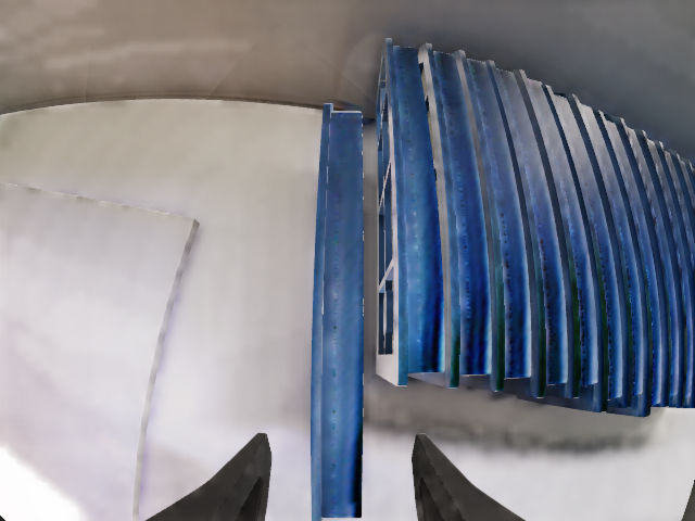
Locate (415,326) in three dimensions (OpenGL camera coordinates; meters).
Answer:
(0.026, -0.025, -0.121)

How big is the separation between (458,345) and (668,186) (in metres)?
0.206

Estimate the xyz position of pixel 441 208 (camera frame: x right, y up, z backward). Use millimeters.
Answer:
(42, 23, -139)

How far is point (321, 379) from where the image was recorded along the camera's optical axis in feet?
0.378

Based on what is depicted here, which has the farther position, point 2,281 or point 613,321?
point 2,281

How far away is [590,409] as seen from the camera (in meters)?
0.113

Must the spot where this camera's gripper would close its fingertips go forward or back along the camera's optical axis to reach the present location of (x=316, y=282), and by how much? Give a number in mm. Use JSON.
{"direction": "forward", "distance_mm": 24}

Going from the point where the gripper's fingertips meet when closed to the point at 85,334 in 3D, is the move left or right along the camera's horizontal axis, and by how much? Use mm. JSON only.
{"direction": "left", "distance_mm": 196}

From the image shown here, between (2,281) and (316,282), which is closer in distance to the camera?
(316,282)

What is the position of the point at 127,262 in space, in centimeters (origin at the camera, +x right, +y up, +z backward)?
(-16.2, -0.1, -20.2)

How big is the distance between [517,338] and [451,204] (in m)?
0.063

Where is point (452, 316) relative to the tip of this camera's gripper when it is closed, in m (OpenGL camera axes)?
(0.042, 0.042, -0.021)

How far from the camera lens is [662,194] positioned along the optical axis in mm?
139

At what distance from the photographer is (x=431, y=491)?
71 mm

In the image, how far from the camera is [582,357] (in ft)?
0.381

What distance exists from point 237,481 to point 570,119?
0.236 meters

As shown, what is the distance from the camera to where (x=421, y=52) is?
0.577 feet

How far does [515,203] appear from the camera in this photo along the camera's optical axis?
0.449ft

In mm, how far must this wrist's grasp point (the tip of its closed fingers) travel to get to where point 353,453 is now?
14

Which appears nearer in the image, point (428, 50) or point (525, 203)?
point (525, 203)

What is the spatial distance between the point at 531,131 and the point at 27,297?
40.7cm

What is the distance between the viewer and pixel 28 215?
0.215m

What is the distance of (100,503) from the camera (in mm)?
147

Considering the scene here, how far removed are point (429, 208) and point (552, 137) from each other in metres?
0.095

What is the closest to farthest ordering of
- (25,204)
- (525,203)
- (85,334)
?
(525,203) → (85,334) → (25,204)

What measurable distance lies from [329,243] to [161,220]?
6.07 inches

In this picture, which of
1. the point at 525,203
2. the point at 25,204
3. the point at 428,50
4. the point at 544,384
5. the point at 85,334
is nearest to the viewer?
the point at 544,384
